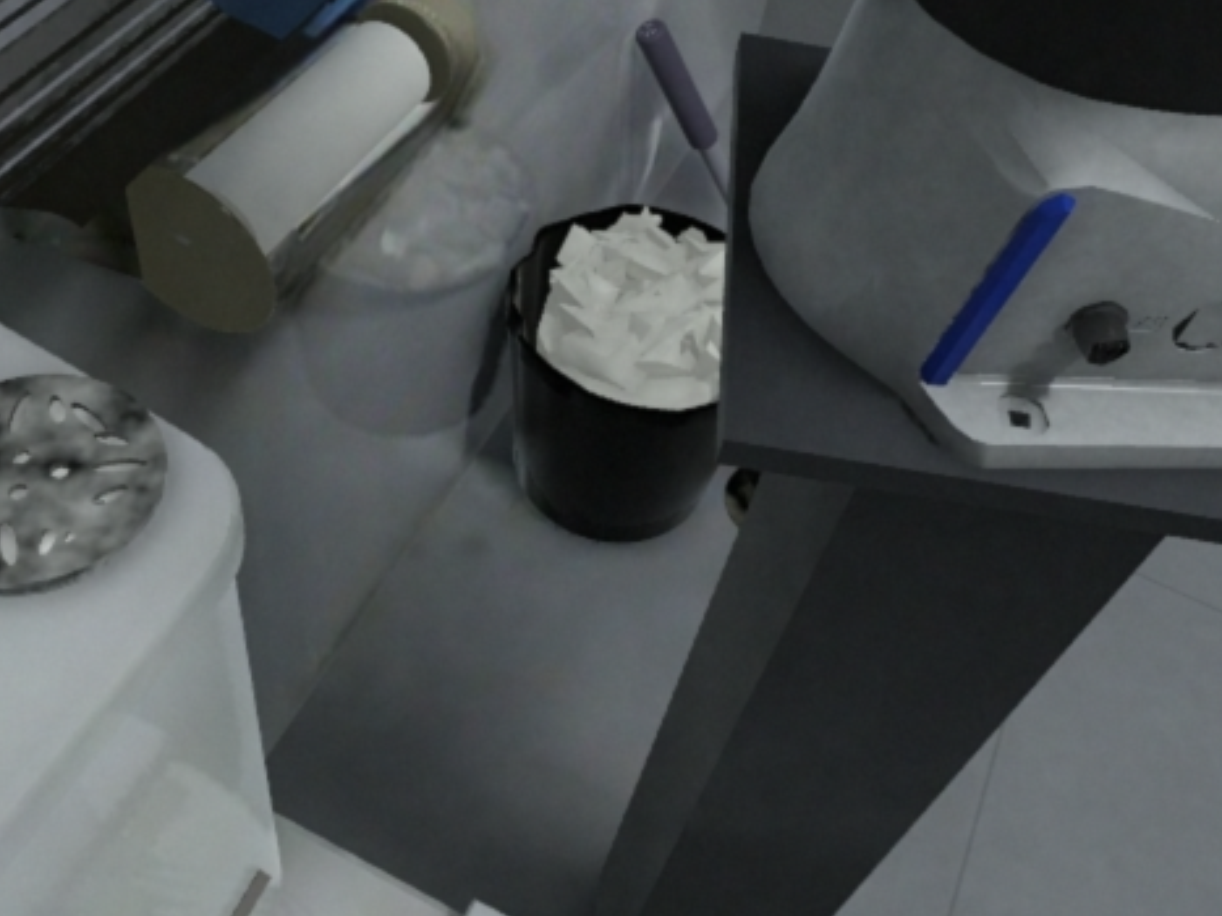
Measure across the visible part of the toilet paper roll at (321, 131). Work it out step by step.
Actual span ≈ 5.0 cm
Opposite edges: (281, 91), (355, 165)
Span in the image = √((355 - 281)² + (165 - 91)²) = 105 px
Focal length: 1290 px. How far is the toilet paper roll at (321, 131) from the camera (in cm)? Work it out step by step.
Depth = focal length × actual span / span in the image = 1290 × 5.0 / 105 = 61.4 cm
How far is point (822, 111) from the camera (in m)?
0.392
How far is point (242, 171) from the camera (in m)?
0.598
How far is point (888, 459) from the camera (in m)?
0.376
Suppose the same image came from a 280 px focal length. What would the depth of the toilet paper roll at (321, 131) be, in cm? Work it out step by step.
Depth = focal length × actual span / span in the image = 280 × 5.0 / 105 = 13.3 cm
